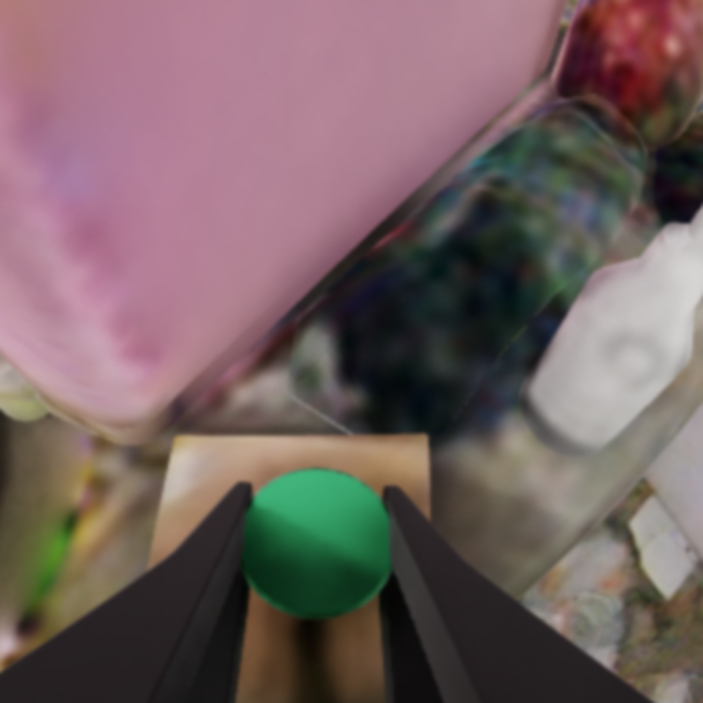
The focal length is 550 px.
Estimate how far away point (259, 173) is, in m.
0.11
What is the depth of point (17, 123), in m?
0.06
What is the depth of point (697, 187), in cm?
18.1
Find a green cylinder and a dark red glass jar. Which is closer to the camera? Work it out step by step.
Green cylinder: at (306, 552), depth ≈ 9.3 cm
Dark red glass jar: at (634, 27), depth ≈ 16.7 cm
Depths: 9.3 < 16.7
Closer: green cylinder
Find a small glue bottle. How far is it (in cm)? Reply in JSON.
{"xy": [593, 398], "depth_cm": 11.8}
